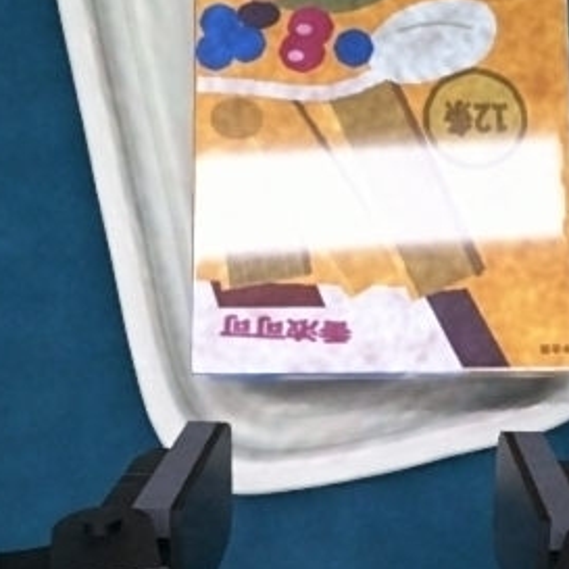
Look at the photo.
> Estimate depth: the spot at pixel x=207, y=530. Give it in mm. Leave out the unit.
136
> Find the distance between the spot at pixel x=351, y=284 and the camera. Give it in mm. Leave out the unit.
202
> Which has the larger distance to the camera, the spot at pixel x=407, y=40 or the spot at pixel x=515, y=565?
spot at pixel x=407, y=40
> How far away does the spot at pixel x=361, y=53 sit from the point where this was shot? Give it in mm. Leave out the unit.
210
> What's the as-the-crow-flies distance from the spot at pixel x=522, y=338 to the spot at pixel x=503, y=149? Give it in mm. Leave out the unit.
44
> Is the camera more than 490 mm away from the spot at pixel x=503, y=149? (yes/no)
no
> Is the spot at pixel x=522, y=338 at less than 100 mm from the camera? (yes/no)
no
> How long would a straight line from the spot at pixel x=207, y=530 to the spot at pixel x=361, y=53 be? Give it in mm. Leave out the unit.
121
